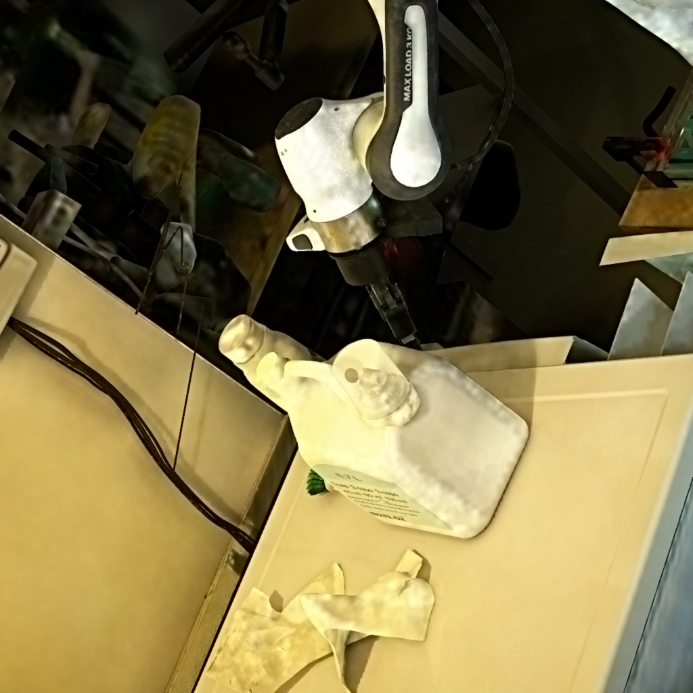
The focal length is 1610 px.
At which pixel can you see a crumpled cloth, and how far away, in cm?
(398,596), 188.9 cm

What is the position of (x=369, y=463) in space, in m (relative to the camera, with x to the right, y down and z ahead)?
(0.026, 0.134, 1.841)

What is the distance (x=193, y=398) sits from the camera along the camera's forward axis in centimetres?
231.2

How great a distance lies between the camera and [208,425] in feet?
7.63

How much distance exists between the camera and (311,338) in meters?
2.78

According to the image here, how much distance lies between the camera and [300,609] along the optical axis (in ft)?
6.74

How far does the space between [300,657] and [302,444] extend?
277 millimetres

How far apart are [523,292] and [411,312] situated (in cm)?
98.5

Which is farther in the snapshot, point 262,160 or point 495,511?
point 262,160

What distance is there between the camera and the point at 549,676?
1.70 meters

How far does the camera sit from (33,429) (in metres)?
2.15

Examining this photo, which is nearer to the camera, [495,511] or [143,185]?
[495,511]

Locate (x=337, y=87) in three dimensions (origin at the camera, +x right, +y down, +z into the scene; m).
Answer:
(-0.017, -0.475, 2.959)

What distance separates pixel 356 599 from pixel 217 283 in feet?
2.81

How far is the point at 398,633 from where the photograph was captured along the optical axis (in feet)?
6.13

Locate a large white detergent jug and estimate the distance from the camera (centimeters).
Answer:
[436, 452], 185.4 centimeters

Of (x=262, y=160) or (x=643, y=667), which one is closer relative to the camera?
(x=643, y=667)

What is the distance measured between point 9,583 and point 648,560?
865 millimetres

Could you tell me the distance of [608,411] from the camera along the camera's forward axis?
186.2 cm
